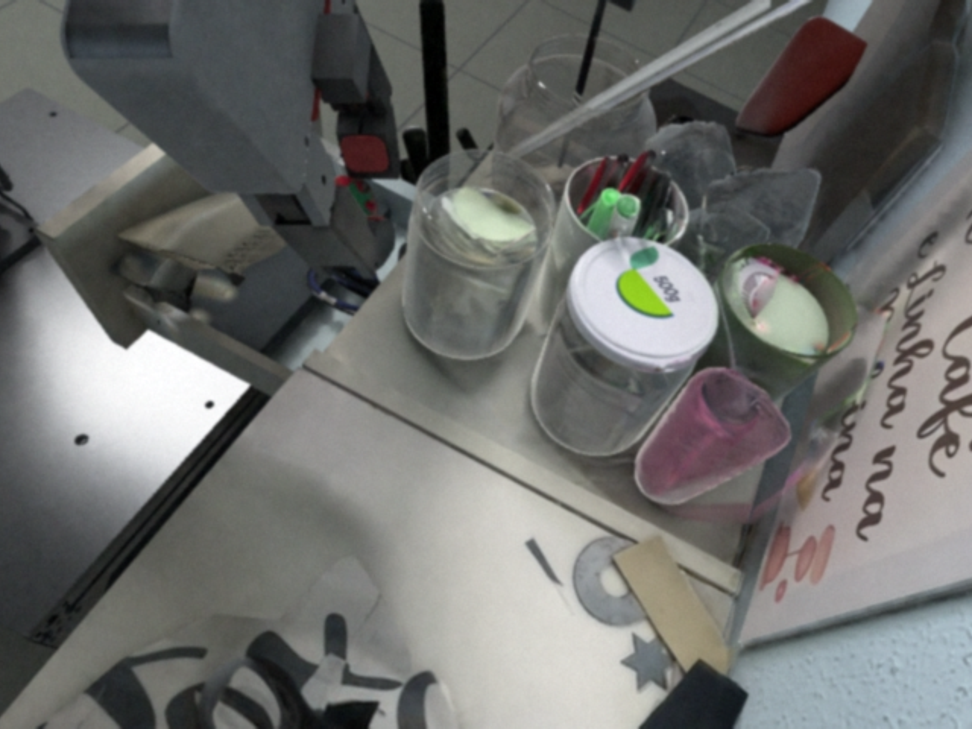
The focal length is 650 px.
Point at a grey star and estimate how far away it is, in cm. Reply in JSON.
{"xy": [646, 664], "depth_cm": 35.8}
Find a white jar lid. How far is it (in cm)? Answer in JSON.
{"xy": [611, 286], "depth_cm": 34.5}
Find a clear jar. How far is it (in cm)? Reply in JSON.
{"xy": [442, 289], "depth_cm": 38.2}
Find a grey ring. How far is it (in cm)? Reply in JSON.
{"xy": [600, 603], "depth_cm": 36.9}
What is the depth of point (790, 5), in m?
0.351
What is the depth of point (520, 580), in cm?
36.8
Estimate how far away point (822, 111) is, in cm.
91.1
